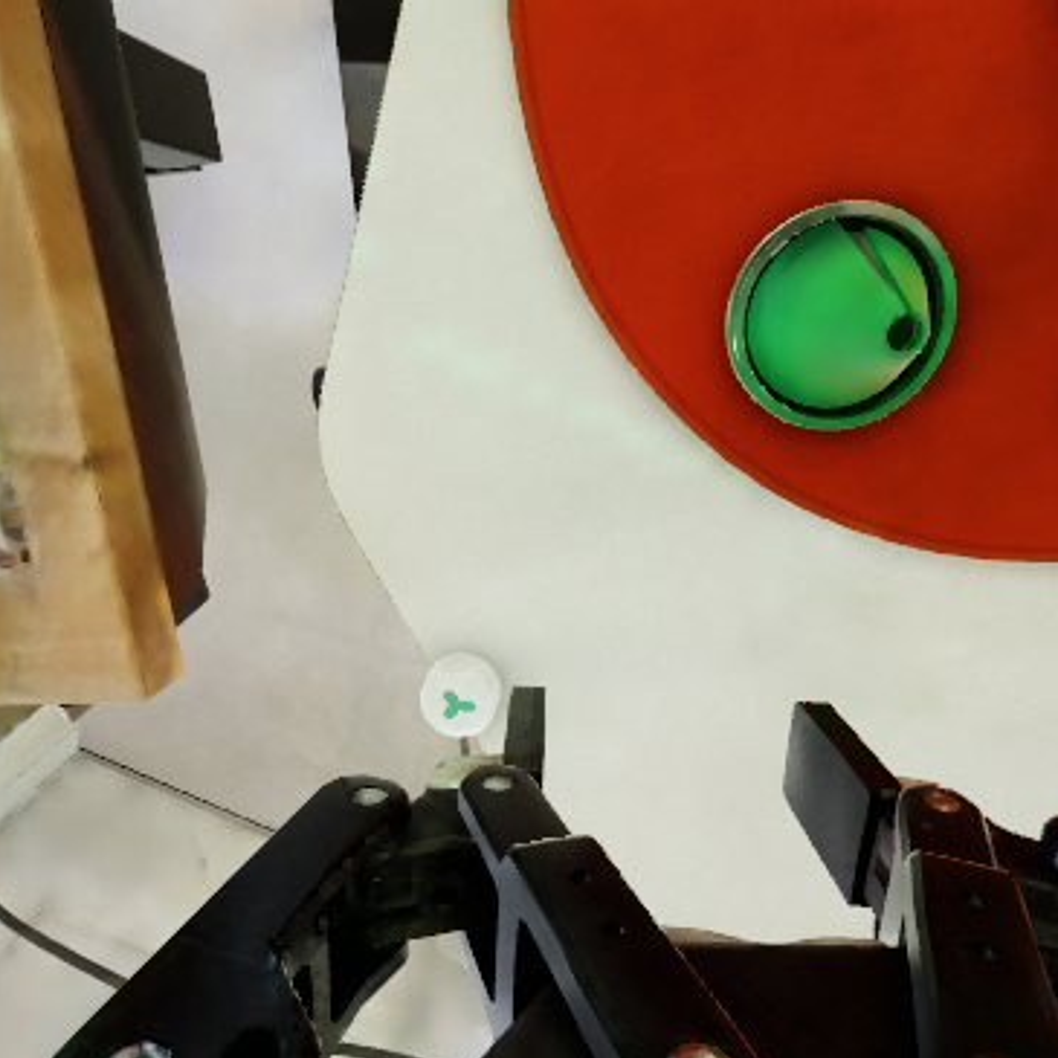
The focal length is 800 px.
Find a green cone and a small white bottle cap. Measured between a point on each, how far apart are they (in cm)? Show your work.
Green cone: pixel (850, 302), depth ≈ 21.5 cm
Small white bottle cap: pixel (459, 708), depth ≈ 31.8 cm
Difference across the image ≈ 16.9 cm
Depth difference = 31.8 - 21.5 = 10.3 cm
Distance = √(difference across the image² + depth difference²) = √(16.9² + 10.3²) = 19.8 cm
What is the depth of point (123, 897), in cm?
106.3
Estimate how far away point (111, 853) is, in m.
1.110
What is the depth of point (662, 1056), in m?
0.069
